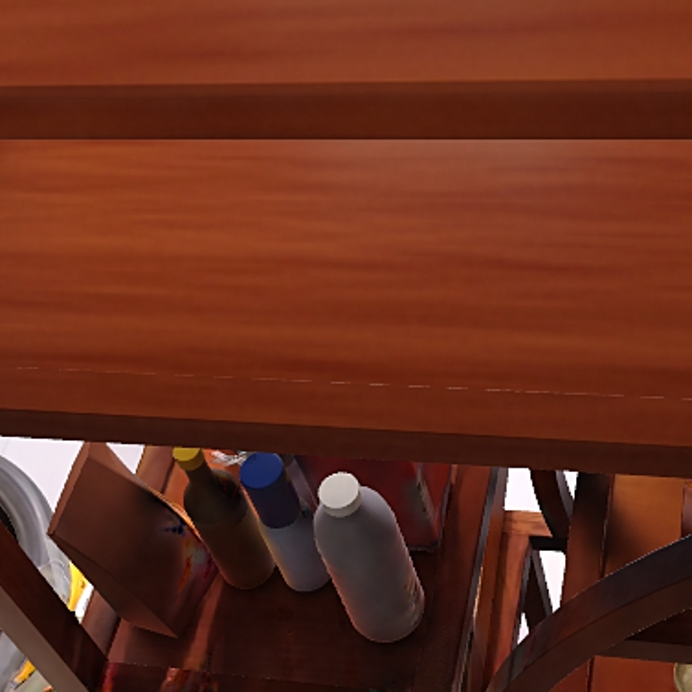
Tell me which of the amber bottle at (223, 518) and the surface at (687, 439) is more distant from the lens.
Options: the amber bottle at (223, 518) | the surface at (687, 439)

the amber bottle at (223, 518)

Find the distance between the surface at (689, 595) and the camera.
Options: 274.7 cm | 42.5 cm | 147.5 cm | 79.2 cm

79.2 cm

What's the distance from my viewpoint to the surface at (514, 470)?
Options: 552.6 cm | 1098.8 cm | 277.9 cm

277.9 cm

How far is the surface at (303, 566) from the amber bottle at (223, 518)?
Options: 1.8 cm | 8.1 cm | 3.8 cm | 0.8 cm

8.1 cm

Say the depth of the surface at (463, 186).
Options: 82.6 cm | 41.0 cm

82.6 cm

